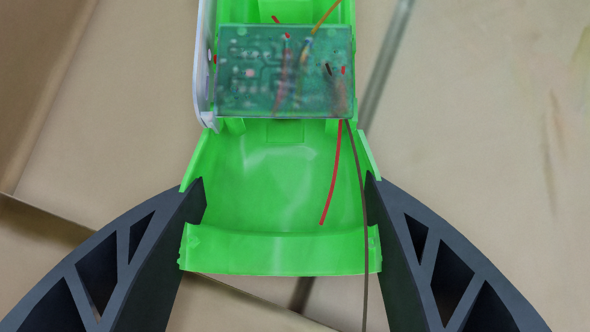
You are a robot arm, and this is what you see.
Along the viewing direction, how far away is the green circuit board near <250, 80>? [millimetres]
122

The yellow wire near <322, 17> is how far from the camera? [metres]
0.127

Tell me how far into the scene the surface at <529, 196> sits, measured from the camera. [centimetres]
15.7

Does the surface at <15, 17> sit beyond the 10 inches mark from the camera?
No

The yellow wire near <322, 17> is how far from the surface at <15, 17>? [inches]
3.3

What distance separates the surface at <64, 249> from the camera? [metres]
0.141

